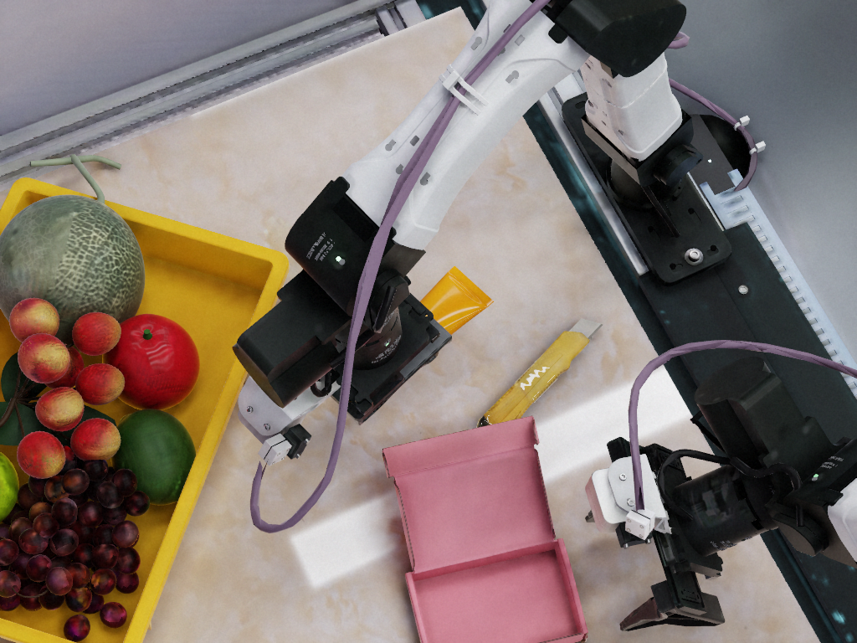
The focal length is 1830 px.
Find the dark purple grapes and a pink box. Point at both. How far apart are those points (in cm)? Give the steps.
Dark purple grapes: pixel (41, 552), depth ≈ 144.5 cm
Pink box: pixel (473, 537), depth ≈ 146.9 cm
Gap in the image plane ≈ 34.2 cm
Depth gap = 146.9 − 144.5 = 2.4 cm
Distance = √(gap in the image plane² + depth gap²) = √(34.2² + 2.4²) = 34.3 cm
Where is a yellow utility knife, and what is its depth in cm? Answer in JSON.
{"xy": [556, 357], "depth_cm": 155.3}
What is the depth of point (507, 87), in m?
1.197
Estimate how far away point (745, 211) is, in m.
1.623
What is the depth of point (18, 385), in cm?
148.8
